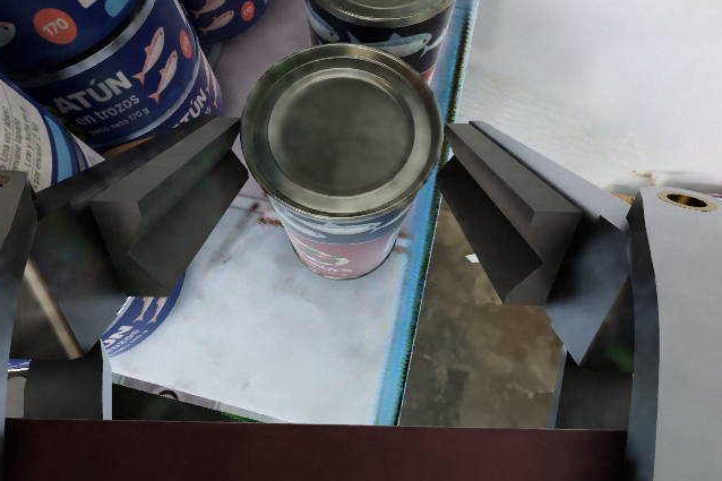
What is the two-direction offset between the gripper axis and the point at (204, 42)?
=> left by 8.4 centimeters, up by 2.7 centimeters
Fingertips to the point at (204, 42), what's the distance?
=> around 14.8 centimeters
